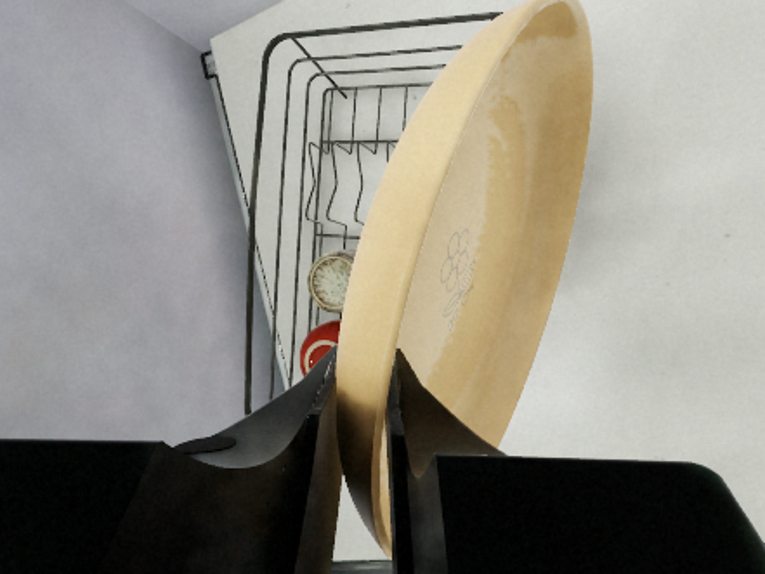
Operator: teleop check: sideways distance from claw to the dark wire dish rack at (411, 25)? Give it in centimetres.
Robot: Right 2.4 centimetres.
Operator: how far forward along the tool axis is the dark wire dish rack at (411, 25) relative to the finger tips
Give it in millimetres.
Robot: Roughly 356 millimetres.
